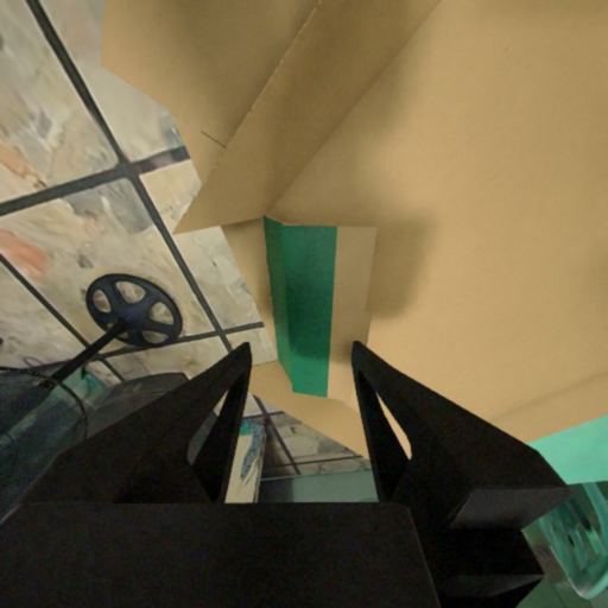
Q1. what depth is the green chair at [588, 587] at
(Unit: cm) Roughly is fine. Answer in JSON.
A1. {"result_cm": 57}

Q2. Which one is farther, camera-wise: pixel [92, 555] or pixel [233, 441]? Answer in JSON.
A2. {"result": "pixel [233, 441]"}

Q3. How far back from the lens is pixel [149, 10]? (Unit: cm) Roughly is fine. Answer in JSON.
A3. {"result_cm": 9}

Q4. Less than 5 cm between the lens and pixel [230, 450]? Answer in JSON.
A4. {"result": false}

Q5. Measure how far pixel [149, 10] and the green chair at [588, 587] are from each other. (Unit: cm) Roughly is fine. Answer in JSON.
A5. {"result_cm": 131}

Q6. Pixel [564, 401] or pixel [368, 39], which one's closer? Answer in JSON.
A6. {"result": "pixel [368, 39]"}

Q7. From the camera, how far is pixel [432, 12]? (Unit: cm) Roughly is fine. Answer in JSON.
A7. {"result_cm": 9}

